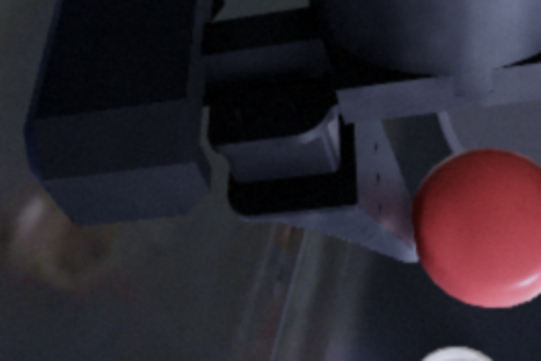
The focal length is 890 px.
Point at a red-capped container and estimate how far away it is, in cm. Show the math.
Location: (470, 232)
Edge pixels: (491, 148), (491, 307)
Span in the image = 307 - 148 = 159 px
Actual span ~ 4.2 cm
Distance = focal length * actual span / span in the image = 890 * 4.2 / 159 = 23.5 cm
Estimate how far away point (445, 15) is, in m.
0.145
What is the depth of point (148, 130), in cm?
17.8
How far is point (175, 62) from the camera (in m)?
0.183
